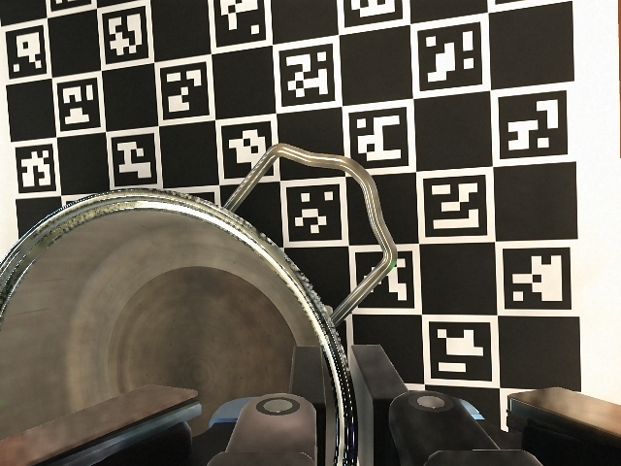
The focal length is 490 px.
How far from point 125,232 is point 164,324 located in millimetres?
28

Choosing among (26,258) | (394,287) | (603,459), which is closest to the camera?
(603,459)

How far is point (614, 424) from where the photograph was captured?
64 mm

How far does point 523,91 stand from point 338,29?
0.053 meters

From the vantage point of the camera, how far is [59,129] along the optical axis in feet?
0.553

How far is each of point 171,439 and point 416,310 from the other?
8.8 centimetres

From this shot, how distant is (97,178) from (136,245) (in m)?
0.041

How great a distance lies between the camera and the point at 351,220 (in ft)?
0.468

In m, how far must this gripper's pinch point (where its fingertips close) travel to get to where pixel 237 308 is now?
0.034

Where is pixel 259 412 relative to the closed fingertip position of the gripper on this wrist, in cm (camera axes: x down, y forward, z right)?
(-1.2, -4.7, -1.4)

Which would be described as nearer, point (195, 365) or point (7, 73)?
point (195, 365)

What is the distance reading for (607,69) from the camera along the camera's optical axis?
0.122 m

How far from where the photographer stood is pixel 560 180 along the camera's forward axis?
127 millimetres

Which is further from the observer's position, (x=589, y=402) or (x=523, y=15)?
(x=523, y=15)

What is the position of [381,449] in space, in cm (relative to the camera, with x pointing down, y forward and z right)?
(3.7, 8.4, 1.2)

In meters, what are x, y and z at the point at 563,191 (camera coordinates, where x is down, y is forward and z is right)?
(-0.011, 0.127, 0.065)

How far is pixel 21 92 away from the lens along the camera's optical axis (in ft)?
0.564

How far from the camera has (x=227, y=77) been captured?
0.493 feet

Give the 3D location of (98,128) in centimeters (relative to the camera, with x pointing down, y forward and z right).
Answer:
(-3.5, 16.4, -7.1)

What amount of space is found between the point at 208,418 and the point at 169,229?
5.3cm

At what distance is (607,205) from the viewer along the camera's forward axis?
0.124 m

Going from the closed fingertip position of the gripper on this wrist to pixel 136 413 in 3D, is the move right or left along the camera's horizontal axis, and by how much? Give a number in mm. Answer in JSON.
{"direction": "left", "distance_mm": 30}

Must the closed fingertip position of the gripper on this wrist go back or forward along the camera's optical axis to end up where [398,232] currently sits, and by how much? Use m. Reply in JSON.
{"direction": "forward", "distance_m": 0.018}

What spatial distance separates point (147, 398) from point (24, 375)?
0.274 ft

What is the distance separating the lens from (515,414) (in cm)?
7.3

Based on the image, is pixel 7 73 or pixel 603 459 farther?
pixel 7 73

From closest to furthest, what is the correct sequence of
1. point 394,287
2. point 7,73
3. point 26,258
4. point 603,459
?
point 603,459
point 26,258
point 394,287
point 7,73
